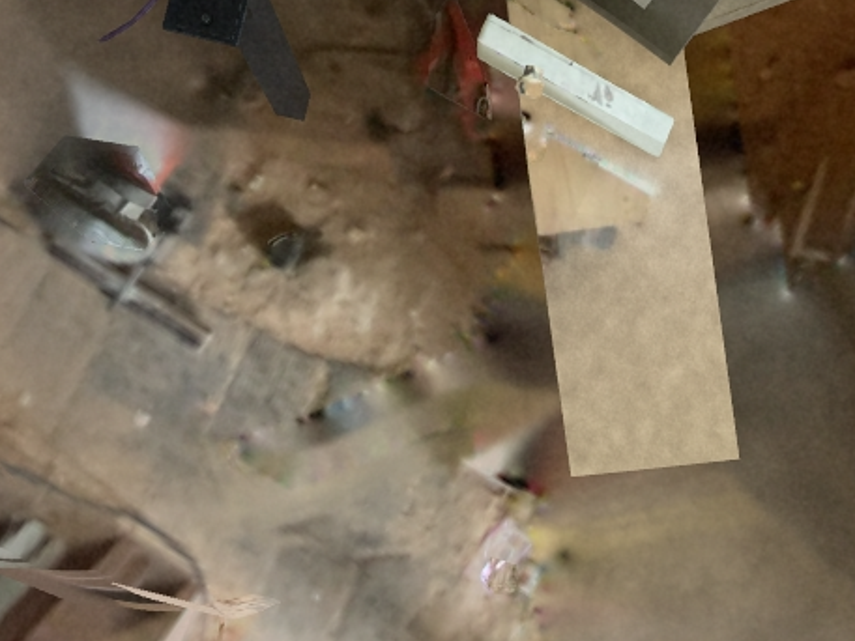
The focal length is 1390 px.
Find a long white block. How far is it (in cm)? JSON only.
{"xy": [511, 60], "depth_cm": 178.1}
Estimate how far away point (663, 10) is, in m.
1.833
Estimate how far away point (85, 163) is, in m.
2.433
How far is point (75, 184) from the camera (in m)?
2.425
